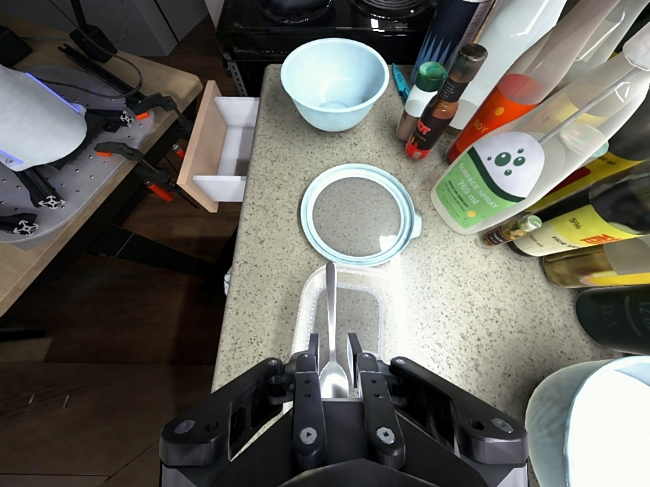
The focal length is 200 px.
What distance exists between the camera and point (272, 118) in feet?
1.345

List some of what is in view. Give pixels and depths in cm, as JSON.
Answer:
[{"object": "clear spray bottle", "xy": [534, 151], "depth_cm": 19.6}, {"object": "light blue bowl", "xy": [549, 430], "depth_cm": 18.5}, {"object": "metal spoon", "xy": [331, 373], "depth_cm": 25.7}, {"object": "round lid", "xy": [340, 224], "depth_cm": 33.0}]

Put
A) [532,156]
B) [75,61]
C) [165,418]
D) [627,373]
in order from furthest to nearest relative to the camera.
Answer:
[75,61]
[165,418]
[627,373]
[532,156]

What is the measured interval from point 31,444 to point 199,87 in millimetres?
866

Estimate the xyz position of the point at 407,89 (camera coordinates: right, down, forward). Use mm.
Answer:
(176, -329, 418)

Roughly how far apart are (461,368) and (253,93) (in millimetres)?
739

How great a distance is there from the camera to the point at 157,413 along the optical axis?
1.651 feet

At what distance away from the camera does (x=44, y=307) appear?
1112mm

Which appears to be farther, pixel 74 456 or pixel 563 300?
pixel 74 456

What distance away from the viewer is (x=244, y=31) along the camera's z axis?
16.27 inches

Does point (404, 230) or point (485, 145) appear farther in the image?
point (404, 230)

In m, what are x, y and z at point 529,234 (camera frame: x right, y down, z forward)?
(0.293, -0.012, 0.280)

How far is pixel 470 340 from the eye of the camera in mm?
277

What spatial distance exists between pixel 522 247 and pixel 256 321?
0.414 meters

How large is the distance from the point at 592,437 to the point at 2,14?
164.5 centimetres

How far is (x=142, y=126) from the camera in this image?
0.467 metres

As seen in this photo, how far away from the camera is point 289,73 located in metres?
0.353

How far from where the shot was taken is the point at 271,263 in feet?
1.025
